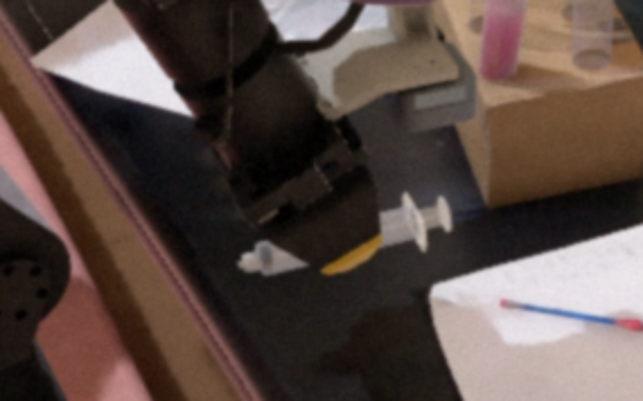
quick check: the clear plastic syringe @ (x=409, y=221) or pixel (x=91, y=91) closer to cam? clear plastic syringe @ (x=409, y=221)
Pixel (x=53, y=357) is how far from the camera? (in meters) 1.331
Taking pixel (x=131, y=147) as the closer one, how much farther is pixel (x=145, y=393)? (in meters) 0.215
